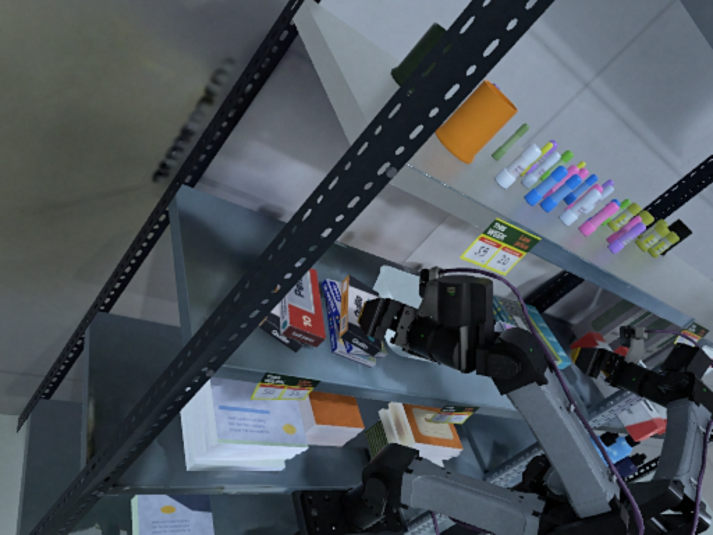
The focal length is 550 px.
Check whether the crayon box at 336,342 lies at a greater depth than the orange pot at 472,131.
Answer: yes
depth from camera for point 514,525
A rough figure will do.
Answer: 74 centimeters
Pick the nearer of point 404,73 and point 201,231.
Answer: point 404,73
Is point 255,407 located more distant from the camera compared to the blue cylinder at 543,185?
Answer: yes
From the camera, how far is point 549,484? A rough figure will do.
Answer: 109 centimeters
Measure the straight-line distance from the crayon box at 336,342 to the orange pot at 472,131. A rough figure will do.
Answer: 42 centimeters
